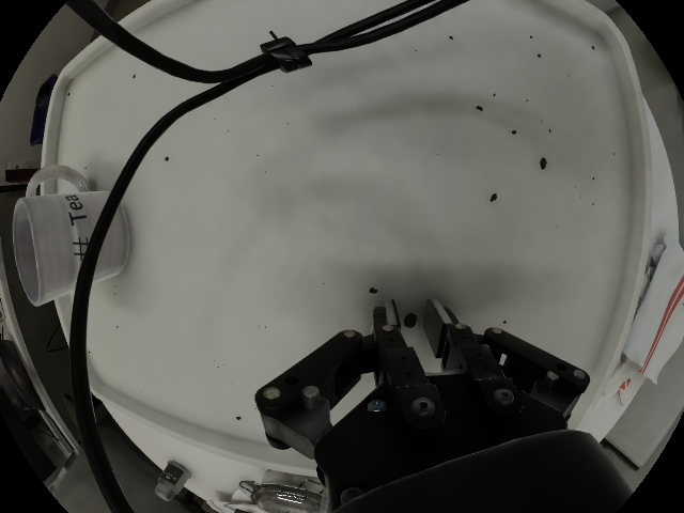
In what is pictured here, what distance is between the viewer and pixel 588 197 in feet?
0.433

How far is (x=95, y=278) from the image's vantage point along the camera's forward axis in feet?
0.473

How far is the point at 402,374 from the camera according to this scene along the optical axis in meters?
0.079

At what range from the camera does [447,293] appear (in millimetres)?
158

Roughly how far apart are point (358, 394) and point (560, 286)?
18.0cm

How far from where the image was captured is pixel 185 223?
0.164m

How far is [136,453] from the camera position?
2.069ft

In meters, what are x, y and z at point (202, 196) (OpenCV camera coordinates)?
(-0.097, -0.042, 0.159)

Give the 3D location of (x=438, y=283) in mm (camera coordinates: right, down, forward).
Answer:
(62, 17, 157)

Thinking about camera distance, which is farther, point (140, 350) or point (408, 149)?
point (140, 350)

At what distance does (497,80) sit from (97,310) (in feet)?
1.417

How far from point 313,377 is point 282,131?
0.453 feet

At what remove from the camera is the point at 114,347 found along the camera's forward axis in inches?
8.11

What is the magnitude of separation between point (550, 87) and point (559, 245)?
0.397 feet

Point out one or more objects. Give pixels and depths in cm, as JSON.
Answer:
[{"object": "small grey shaker", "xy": [177, 476], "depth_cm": 23.5}]

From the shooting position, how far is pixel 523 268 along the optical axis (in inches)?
5.88

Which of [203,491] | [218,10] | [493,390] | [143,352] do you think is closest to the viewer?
[493,390]

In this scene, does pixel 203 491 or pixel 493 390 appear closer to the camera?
pixel 493 390
